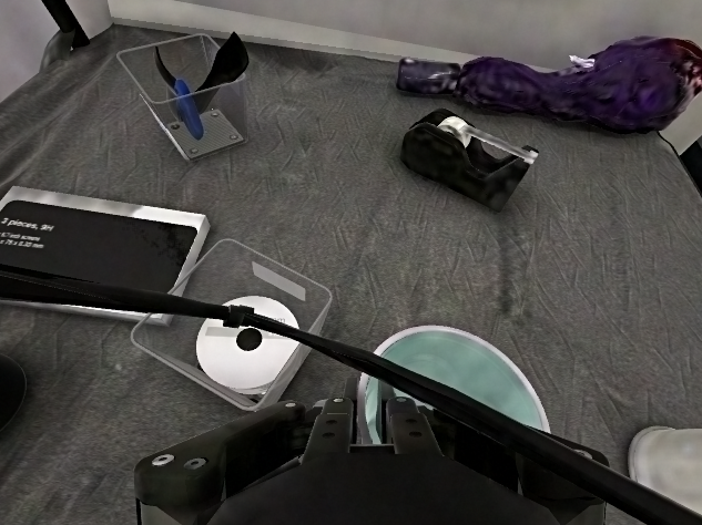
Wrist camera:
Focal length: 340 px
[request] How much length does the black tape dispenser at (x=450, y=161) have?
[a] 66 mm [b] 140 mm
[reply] b
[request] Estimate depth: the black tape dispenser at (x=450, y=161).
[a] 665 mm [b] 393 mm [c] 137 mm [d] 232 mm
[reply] b
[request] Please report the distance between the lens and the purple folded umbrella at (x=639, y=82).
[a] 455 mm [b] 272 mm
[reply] a
